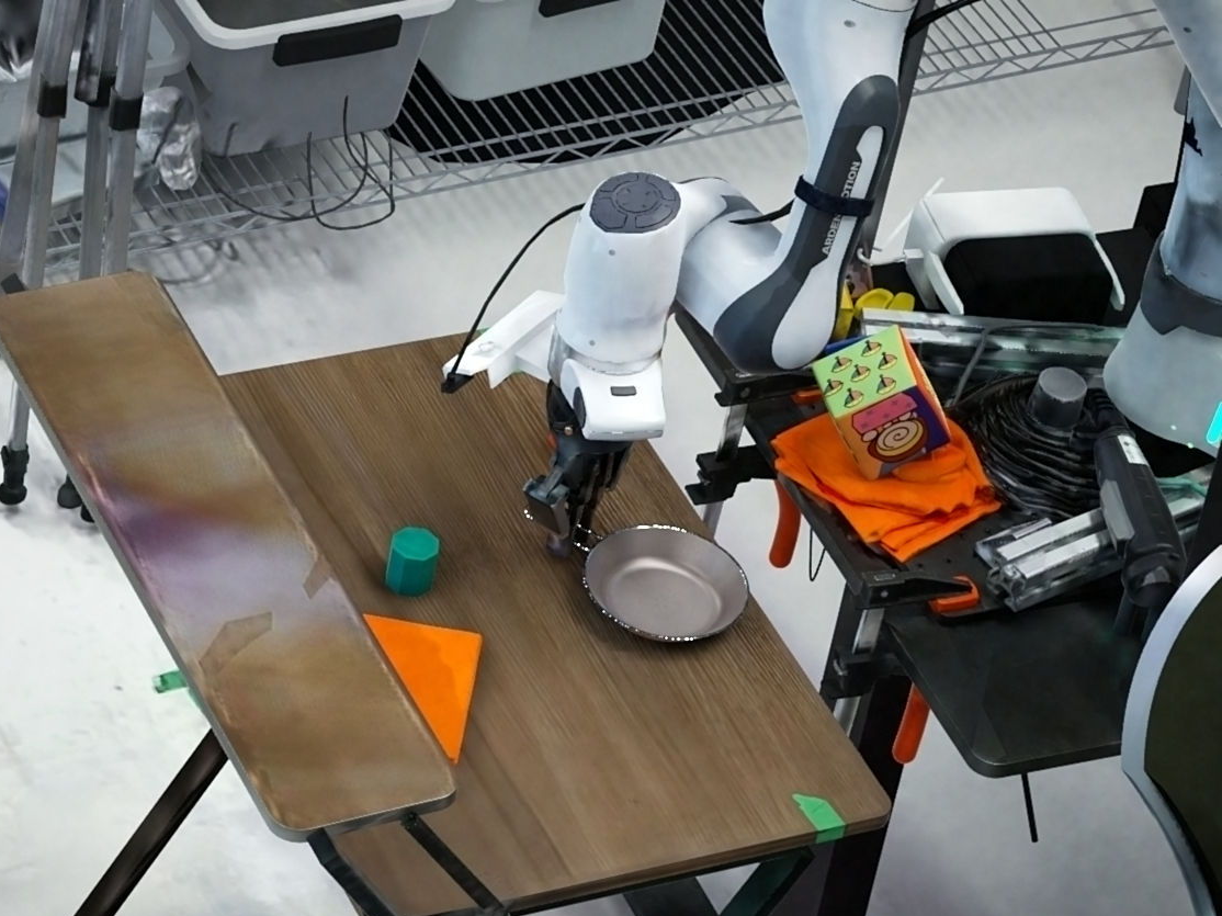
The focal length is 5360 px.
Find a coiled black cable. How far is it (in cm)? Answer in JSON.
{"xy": [996, 410], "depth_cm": 446.4}
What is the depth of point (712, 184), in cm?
421.0
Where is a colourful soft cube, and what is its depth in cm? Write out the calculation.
Location: (900, 419)
Opposite edges: (850, 339), (910, 460)
Apparent size = √((910 - 850)² + (460 - 339)²) = 135 px
True size ≈ 11.7 cm
Distance from the camera = focal length × true size / apparent size = 5360 × 11.7 / 135 = 464.5 cm
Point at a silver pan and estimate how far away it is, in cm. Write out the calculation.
Location: (688, 598)
Opposite edges: (584, 581), (749, 584)
Apparent size = √((749 - 584)² + (584 - 581)²) = 165 px
True size ≈ 13.5 cm
Distance from the camera = focal length × true size / apparent size = 5360 × 13.5 / 165 = 438.5 cm
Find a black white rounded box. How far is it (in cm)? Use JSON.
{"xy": [995, 274], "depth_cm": 455.2}
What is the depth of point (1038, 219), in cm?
461.4
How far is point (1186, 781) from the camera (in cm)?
372.0
